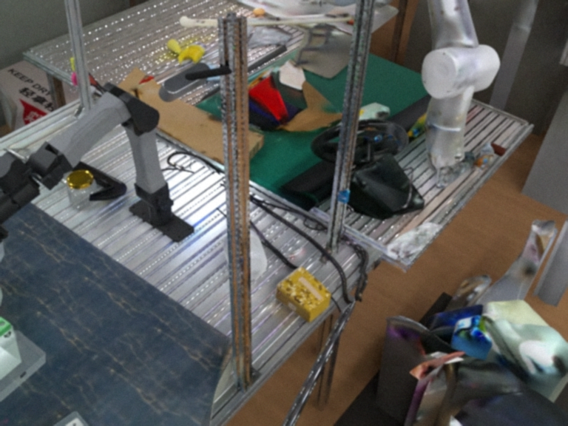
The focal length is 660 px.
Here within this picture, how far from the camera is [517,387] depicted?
1.863m

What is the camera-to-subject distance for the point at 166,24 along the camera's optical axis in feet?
9.270

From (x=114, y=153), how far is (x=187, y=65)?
25.95 inches

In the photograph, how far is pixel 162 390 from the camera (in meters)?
1.464

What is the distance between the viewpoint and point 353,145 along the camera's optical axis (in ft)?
5.122

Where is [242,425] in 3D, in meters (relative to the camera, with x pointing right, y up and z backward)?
(-0.137, -0.712, -2.225)

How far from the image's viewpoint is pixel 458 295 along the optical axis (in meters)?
2.146

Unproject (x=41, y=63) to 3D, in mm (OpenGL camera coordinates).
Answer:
(-924, 569, -2535)

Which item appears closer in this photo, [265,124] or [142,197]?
[142,197]

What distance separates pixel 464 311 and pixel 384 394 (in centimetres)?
42.8

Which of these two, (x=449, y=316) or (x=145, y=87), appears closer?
(x=449, y=316)

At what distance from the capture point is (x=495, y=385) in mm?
1858

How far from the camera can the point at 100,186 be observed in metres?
1.960

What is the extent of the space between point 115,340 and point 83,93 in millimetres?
955

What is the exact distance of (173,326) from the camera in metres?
1.594

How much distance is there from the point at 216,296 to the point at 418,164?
88.7cm

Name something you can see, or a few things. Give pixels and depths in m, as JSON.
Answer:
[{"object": "yellow package", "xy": [300, 284], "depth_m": 1.644}, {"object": "clear jar", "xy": [82, 194], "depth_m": 1.838}]

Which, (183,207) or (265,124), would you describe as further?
(265,124)
